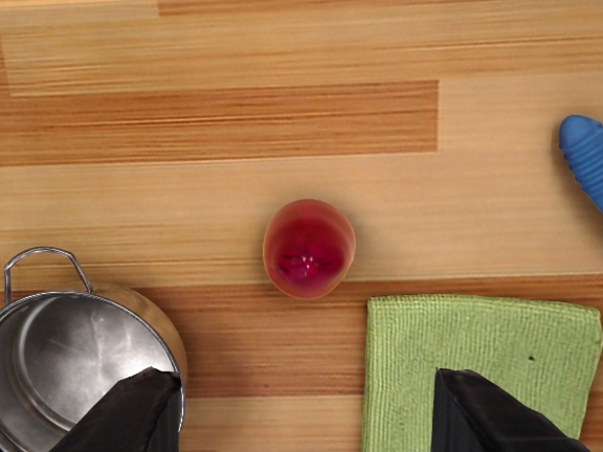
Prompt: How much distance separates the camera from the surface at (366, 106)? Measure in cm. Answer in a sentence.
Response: I'd estimate 26.2 centimeters.

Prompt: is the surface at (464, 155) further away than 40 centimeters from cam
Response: no

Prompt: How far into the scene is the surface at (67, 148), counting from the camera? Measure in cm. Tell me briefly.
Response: Close to 26.8 centimeters.

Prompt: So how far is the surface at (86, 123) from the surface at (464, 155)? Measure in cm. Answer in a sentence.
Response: That's roughly 16.8 centimeters.

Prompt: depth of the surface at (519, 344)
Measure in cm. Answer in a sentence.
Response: The camera is 28.3 centimeters from the surface at (519, 344).

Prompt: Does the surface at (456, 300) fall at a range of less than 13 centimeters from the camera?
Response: no

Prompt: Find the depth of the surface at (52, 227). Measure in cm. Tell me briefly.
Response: About 27.8 centimeters.

